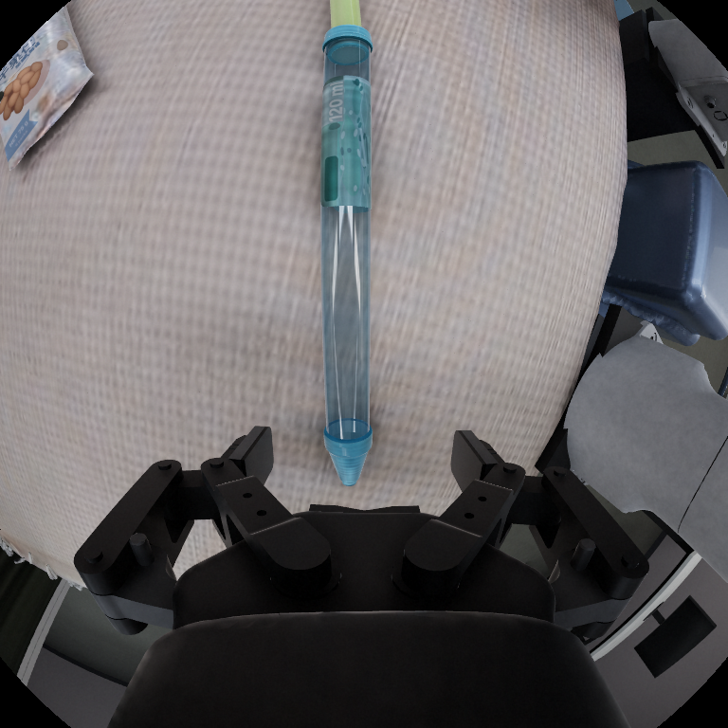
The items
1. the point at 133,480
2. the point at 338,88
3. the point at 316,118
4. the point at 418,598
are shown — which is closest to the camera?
the point at 418,598

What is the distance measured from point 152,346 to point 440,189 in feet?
0.71

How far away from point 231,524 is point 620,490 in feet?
0.94

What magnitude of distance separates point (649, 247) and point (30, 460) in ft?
2.47

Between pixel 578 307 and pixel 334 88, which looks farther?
pixel 578 307

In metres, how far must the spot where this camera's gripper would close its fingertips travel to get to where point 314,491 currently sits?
0.12

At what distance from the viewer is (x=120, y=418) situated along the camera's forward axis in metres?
0.20

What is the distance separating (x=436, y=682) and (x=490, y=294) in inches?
8.78

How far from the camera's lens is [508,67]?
0.15m

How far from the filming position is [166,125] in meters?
0.14

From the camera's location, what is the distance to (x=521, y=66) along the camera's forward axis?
0.15m

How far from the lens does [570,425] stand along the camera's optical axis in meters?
0.24

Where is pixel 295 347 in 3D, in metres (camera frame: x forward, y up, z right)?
(0.202, 0.011, -0.044)

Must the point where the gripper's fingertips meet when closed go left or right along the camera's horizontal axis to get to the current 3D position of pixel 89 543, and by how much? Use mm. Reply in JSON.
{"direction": "left", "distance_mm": 66}

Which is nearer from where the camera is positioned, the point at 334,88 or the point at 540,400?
the point at 334,88

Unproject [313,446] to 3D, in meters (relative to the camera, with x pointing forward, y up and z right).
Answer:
(0.226, -0.060, -0.037)

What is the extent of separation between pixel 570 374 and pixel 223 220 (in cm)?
29.4

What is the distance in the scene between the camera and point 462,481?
0.420ft

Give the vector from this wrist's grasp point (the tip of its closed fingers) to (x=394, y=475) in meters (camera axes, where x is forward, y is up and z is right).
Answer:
(0.094, -0.050, 0.025)

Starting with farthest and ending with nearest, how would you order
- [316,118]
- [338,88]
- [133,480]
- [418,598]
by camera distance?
[133,480] > [316,118] > [338,88] > [418,598]

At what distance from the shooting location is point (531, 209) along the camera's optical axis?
19.4 centimetres

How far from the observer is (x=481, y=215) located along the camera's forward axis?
7.52 inches

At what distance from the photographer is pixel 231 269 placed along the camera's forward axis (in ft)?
0.59

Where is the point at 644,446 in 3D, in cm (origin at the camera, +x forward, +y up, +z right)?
(16.9, -6.1, 20.8)

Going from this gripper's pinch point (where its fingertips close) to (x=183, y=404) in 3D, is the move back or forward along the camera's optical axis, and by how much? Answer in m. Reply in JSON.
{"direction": "forward", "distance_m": 0.051}

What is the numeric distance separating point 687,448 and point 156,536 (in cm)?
28.6
